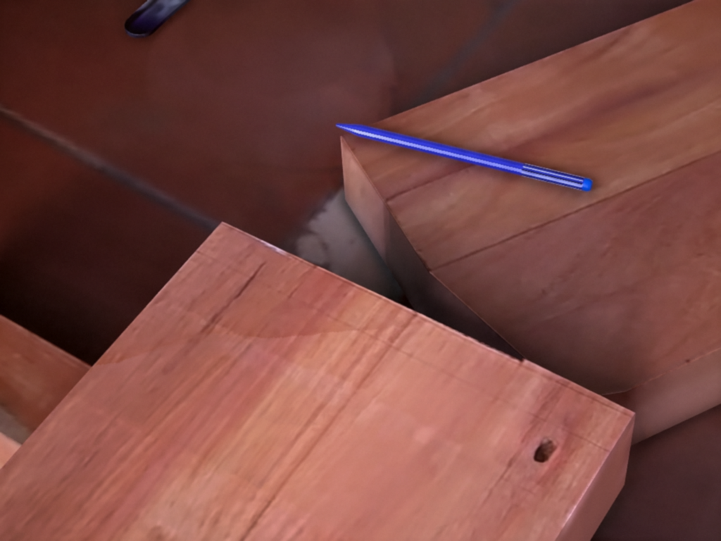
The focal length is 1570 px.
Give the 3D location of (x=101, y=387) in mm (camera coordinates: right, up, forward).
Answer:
(-112, -51, 682)

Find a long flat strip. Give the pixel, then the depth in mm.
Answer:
(153, 13), 998 mm

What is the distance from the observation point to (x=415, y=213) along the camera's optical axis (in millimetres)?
815

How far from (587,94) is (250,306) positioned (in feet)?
0.86

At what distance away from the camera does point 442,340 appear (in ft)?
2.26

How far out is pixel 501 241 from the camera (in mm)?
800

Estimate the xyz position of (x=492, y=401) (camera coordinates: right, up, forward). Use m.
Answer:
(0.056, -0.056, 0.667)

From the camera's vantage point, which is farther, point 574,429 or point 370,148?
point 370,148

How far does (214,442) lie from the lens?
0.66m

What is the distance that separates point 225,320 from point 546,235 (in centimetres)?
18.8

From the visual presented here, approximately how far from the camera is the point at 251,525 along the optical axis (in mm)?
634

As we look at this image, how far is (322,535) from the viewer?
24.80 inches

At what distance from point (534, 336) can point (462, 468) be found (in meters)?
0.13

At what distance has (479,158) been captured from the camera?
0.83 meters

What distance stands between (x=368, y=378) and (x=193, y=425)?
0.08m

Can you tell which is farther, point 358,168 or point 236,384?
point 358,168

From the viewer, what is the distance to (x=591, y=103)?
2.822 ft

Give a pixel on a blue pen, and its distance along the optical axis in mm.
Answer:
(489, 163), 828 mm

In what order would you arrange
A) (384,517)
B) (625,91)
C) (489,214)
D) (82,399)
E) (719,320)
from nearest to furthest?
(384,517), (82,399), (719,320), (489,214), (625,91)
